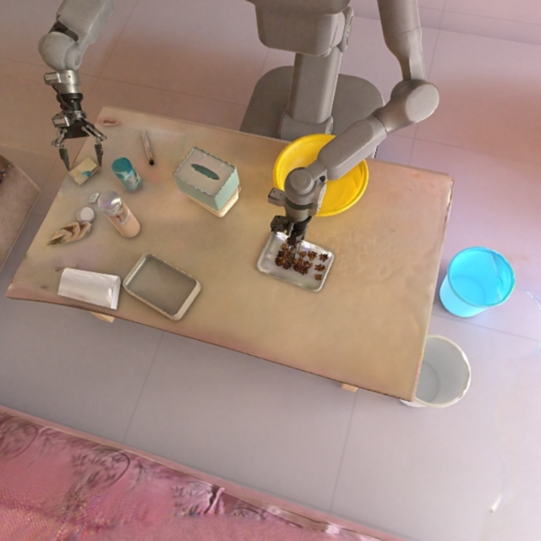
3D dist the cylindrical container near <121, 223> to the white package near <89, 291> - 23 cm
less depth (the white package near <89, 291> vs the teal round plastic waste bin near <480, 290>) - the white package
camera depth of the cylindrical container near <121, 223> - 151 cm
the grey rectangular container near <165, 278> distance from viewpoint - 154 cm
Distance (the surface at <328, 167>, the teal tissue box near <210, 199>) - 43 cm
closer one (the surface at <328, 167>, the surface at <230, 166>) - the surface at <328, 167>
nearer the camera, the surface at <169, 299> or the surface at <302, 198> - the surface at <302, 198>
